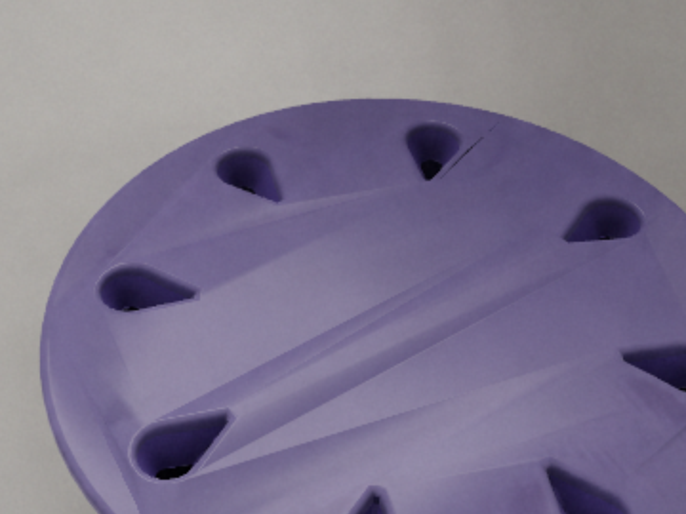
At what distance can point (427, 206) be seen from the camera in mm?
215

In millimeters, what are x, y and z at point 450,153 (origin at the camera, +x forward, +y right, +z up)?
(226, 12, 12)

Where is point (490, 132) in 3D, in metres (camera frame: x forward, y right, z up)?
(0.226, 0.017, 0.014)

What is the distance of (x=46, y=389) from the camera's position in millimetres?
198

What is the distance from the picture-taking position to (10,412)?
0.267 meters

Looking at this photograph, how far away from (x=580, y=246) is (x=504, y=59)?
0.385 feet

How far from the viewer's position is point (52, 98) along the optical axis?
1.028 feet

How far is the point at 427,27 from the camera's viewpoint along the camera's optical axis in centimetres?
32.9

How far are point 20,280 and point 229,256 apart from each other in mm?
83

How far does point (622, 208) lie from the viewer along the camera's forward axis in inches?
8.58

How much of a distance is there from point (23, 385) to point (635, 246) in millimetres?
97

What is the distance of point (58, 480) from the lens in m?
0.258

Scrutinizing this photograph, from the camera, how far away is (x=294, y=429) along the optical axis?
0.193 metres

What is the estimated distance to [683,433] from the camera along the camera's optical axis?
195 mm

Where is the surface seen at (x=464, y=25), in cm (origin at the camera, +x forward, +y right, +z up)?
(33.0, 2.0, 3.9)
